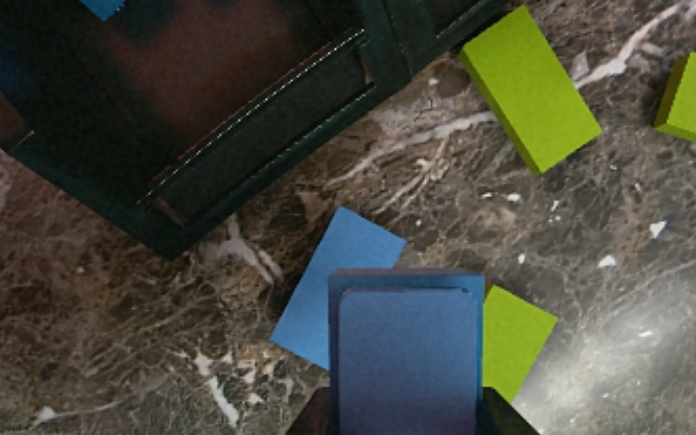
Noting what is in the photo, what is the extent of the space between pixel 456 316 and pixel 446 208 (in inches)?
5.00

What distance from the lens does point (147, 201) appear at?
0.515 feet

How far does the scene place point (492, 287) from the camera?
0.568 feet

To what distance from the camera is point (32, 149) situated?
0.431 feet

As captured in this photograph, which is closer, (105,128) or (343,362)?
(343,362)

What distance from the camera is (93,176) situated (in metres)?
0.143

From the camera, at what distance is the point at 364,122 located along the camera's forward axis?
0.205 m

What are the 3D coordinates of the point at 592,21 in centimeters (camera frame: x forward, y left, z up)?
(20.3, -11.3, 8.6)

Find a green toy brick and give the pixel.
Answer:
(521, 95)

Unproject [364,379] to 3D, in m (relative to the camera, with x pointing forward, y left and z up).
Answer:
(0.078, -0.004, -0.032)

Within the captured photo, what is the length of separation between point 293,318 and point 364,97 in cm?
9.2

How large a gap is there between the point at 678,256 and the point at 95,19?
0.287m

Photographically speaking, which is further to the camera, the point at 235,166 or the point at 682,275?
the point at 682,275

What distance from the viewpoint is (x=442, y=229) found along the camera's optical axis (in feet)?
0.655

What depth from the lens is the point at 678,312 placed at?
19.1 cm

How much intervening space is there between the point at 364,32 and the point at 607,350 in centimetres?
17.7

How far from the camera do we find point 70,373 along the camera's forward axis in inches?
8.00

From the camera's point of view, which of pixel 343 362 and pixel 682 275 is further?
pixel 682 275
